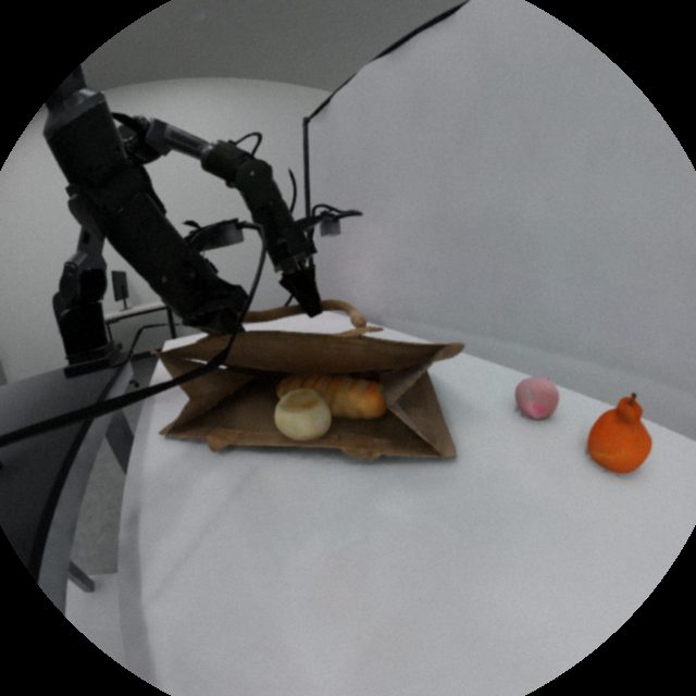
The estimated depth of pixel x=284, y=235 from the camera is 33.8 centimetres.
The depth gap between the orange mandarin fruit near x=623, y=431 and the farther pink rounded fruit near x=543, y=398 is 11.7 centimetres.
Measured from the camera, the farther of pixel x=376, y=559 and pixel x=239, y=397 is pixel x=239, y=397.
The camera is separated from pixel x=580, y=513 by 14.7 centimetres.
